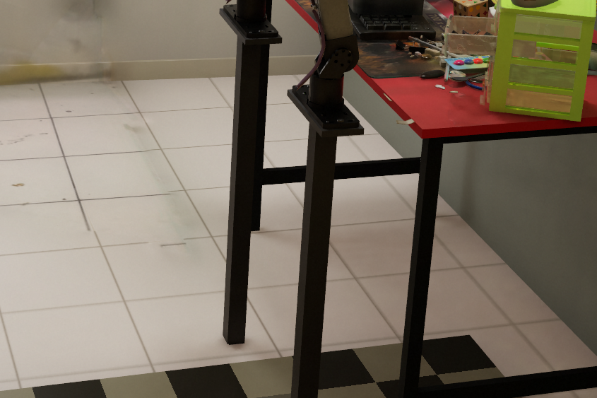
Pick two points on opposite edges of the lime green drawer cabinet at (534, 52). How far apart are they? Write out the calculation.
Physical size ~ 26.5 cm
Edge pixels: (444, 42), (589, 59)
Size in the image = sqrt((589 - 444)**2 + (59 - 42)**2) = 146 px
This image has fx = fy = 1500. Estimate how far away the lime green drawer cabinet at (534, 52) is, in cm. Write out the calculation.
Distance = focal length * physical size / size in the image = 1500 * 26.5 / 146 = 272.3 cm
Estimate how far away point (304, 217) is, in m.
2.856
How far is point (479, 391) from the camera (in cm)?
304.7
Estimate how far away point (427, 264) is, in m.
2.886
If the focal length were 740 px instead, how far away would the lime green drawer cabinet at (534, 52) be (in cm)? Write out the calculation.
Distance = focal length * physical size / size in the image = 740 * 26.5 / 146 = 134.3 cm
